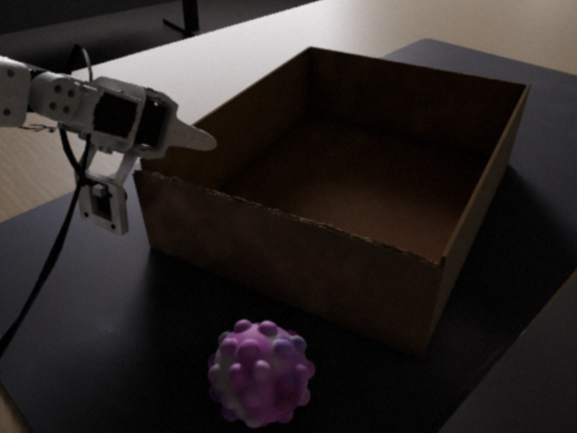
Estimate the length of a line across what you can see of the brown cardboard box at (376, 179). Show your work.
Real span ≈ 25.2 cm
Endpoints: (211, 111), (481, 223)
Apparent span = sqrt((481 - 211)^2 + (223 - 111)^2) = 292 px
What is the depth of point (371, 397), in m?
0.348
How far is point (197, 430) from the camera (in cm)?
33.2
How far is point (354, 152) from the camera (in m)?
0.595
